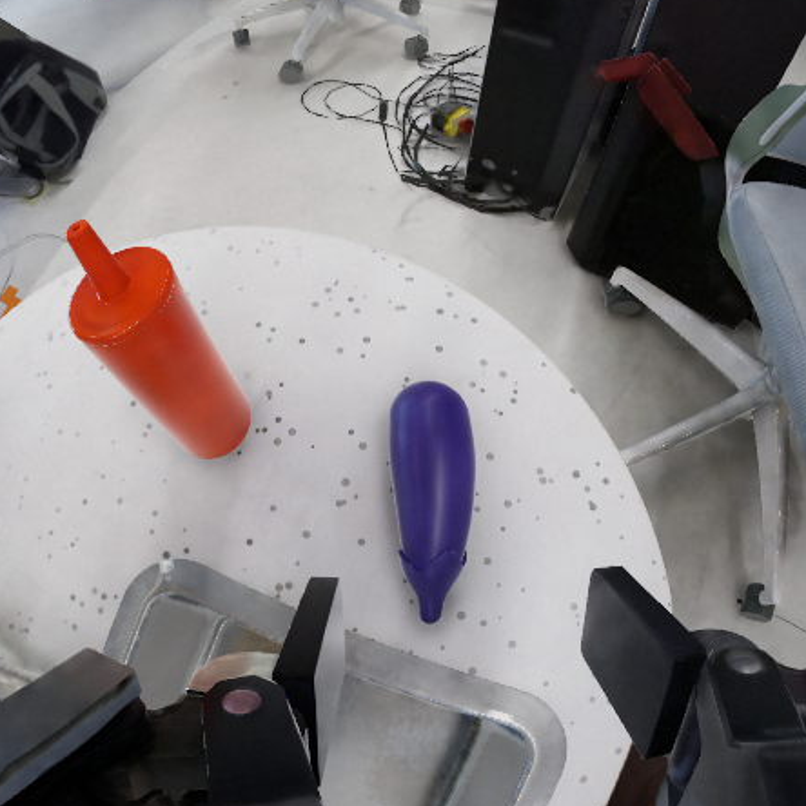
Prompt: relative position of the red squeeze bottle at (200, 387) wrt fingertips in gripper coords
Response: 80 millimeters to the left, 40 millimeters up and 62 millimeters forward.

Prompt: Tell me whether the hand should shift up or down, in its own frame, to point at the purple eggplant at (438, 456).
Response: Up.

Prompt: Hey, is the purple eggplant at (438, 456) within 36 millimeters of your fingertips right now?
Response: Nope.

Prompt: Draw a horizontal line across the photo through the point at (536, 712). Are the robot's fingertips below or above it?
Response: Above.

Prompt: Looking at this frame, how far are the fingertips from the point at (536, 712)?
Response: 99 millimeters.

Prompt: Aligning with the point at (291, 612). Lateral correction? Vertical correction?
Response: 55 millimeters to the left and 44 millimeters down.

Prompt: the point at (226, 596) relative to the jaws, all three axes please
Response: 81 millimeters to the left, 40 millimeters down and 70 millimeters forward.

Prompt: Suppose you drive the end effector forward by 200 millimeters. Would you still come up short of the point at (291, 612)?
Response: Nope.

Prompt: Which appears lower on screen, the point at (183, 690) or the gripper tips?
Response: The point at (183, 690).

